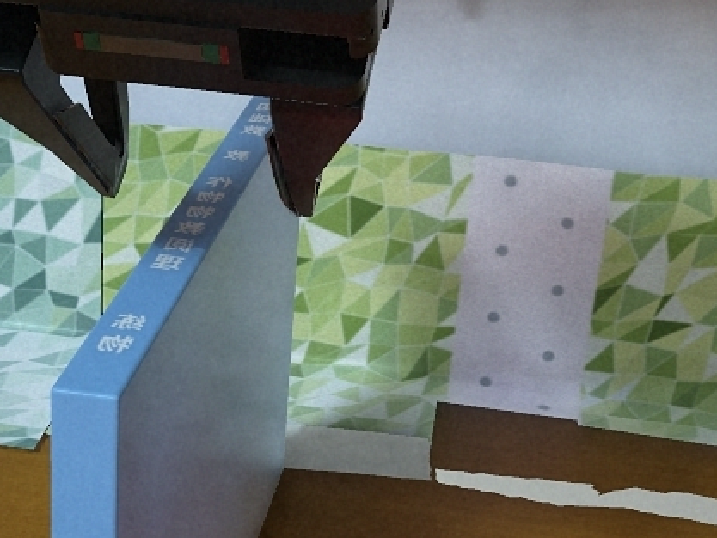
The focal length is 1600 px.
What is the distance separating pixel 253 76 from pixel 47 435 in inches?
13.41

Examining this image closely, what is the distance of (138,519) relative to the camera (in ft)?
1.260

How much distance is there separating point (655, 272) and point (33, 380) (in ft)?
0.888

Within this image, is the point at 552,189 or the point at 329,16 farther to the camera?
the point at 552,189

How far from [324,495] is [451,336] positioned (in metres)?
0.119

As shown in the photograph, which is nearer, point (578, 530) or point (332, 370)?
point (578, 530)

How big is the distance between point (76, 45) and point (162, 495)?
126mm

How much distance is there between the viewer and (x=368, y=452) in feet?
2.128

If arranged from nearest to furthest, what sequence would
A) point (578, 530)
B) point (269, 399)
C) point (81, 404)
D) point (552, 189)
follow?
1. point (81, 404)
2. point (269, 399)
3. point (578, 530)
4. point (552, 189)

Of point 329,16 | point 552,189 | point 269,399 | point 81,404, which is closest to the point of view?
point 329,16

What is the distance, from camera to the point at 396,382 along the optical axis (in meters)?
0.710

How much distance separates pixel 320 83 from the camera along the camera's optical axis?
339mm

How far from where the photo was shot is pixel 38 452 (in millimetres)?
634

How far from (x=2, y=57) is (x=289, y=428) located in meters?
0.332

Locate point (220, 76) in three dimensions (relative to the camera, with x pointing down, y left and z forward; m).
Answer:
(-0.041, 0.029, 0.341)

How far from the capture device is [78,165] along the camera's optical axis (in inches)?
15.81

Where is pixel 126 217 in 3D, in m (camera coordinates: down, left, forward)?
(-0.023, 0.102, 0.703)

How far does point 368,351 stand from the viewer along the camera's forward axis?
2.353 ft

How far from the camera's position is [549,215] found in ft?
2.238

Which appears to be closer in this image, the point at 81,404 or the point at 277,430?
the point at 81,404

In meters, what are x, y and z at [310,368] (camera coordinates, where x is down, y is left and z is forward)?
(0.045, 0.022, 0.715)

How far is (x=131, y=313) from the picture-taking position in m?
0.387

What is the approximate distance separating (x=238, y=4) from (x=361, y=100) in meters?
0.036
